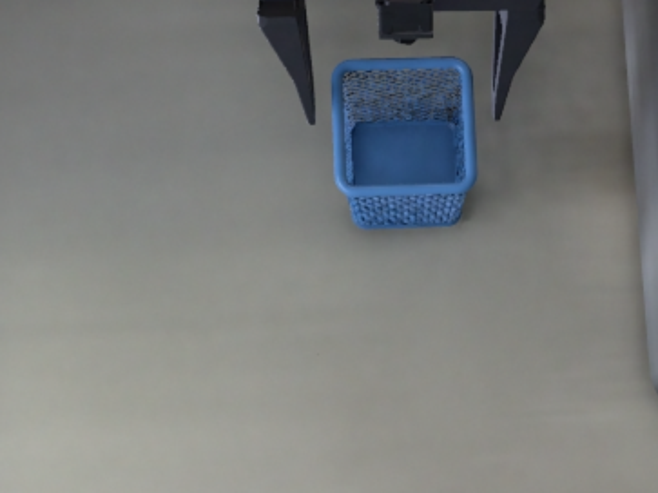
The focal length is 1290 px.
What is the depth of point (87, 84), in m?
0.802
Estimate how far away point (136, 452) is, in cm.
77.4
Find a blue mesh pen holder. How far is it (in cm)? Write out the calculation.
Location: (387, 194)
Endpoints: (333, 145), (476, 140)
Span in pixels = sqrt((476 - 333)^2 + (145 - 140)^2) = 143 px
Physical span ≈ 7.8 cm
Depth = focal length * physical span / span in pixels = 1290 * 7.8 / 143 = 70.4 cm
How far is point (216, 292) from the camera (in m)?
0.790
